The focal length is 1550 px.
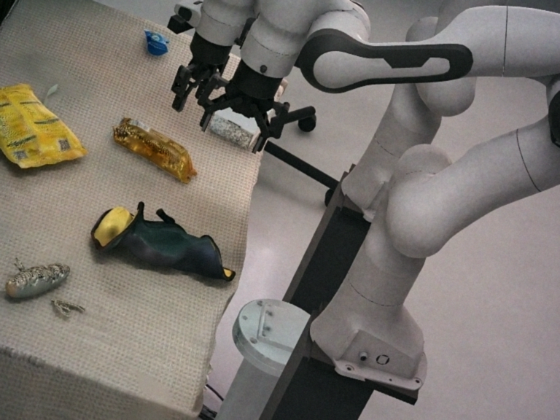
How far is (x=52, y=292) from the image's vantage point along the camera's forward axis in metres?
2.60

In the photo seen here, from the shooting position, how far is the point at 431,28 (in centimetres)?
301.7

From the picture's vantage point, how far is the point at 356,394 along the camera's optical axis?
2745mm

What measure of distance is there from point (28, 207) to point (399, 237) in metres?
0.69

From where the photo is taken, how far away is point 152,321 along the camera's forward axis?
2.64m

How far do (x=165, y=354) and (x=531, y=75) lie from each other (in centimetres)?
75.6

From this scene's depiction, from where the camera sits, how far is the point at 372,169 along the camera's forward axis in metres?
3.10

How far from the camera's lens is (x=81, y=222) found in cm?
278.3

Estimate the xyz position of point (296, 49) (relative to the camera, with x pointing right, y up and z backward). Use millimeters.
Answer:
(26, 253, -2449)

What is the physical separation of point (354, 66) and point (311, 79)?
0.07 metres

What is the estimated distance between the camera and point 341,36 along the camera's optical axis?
92.09 inches

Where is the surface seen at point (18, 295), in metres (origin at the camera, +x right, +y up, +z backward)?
(-0.427, -0.140, -2.534)

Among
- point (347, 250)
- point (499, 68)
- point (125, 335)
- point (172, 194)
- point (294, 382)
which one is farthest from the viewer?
point (347, 250)

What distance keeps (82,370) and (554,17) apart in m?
0.93

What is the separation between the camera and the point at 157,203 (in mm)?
2914

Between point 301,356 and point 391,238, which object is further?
point 301,356

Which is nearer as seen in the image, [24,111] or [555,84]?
[555,84]
